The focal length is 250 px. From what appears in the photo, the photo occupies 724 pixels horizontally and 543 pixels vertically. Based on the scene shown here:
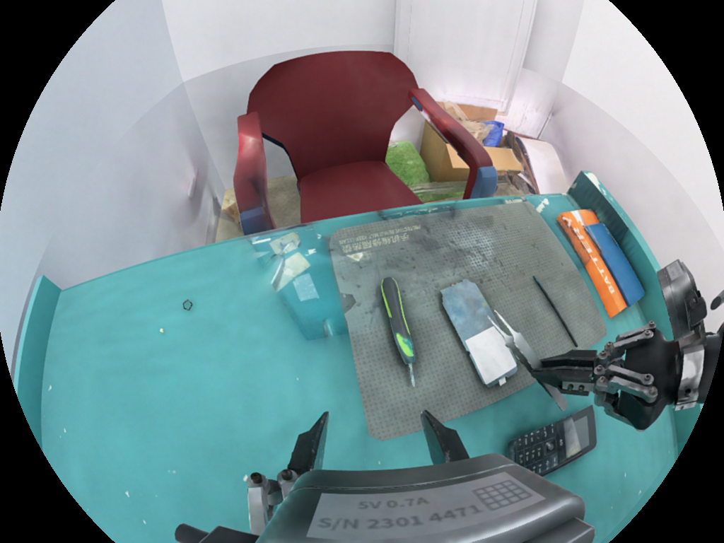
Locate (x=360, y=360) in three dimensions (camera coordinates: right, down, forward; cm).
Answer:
(-0.1, 8.6, 23.3)

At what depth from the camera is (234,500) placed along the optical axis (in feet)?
0.491

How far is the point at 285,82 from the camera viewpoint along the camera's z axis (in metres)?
0.649

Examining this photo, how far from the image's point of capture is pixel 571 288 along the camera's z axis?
0.272 m

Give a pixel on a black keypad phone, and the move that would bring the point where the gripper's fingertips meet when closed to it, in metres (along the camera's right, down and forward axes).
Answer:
(553, 443), offset (0.184, 0.078, 0.008)

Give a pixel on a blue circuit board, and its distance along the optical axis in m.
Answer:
(471, 302), 0.257 m

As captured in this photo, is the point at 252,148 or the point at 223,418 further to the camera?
the point at 252,148

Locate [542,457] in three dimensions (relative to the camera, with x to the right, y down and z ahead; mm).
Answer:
(177, 183, 154)

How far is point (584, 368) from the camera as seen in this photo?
0.135m

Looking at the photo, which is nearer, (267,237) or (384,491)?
(384,491)

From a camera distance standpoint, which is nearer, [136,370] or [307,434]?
[307,434]

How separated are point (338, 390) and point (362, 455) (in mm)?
67

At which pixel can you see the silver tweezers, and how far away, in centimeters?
(528, 361), 18.1 centimeters

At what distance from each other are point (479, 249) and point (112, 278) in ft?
1.907

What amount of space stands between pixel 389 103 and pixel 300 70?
0.350 metres

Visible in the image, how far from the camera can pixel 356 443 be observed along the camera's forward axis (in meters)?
0.191

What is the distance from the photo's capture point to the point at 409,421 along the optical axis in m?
0.201

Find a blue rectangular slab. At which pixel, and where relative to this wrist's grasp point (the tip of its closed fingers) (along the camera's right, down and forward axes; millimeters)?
[631, 283], offset (435, -77, 93)

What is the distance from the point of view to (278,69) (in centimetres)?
58.8

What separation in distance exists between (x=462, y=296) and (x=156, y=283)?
1.320 ft

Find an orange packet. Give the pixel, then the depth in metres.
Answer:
[597,273], 0.270 metres

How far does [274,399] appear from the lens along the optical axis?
0.693ft
